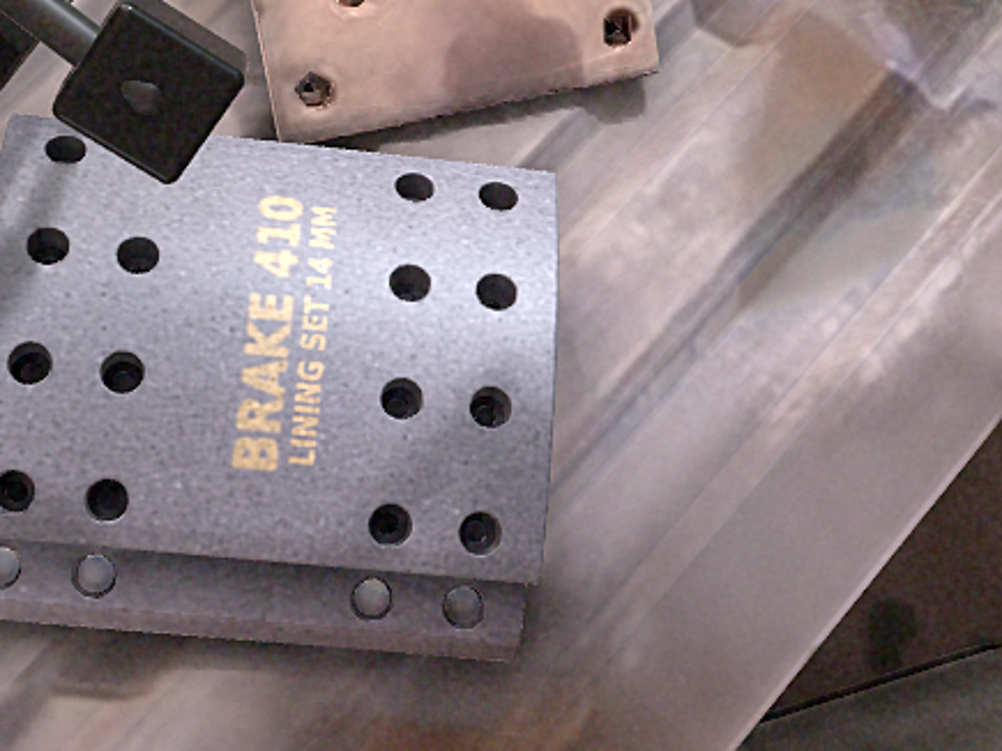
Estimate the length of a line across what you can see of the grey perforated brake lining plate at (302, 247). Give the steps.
Real size ≈ 15.2 cm
Edges: (239, 559), (277, 143)
Size in the image = √((277 − 239)² + (559 − 143)²) = 418 px
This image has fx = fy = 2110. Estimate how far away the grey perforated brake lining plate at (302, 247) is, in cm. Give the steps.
Depth = focal length × real size ÷ size in the image = 2110 × 15.2 ÷ 418 = 76.7 cm
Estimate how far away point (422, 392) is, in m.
0.714
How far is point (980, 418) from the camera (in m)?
0.792
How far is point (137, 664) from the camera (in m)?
0.722
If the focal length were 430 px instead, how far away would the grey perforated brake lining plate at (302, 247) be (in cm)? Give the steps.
Depth = focal length × real size ÷ size in the image = 430 × 15.2 ÷ 418 = 15.6 cm
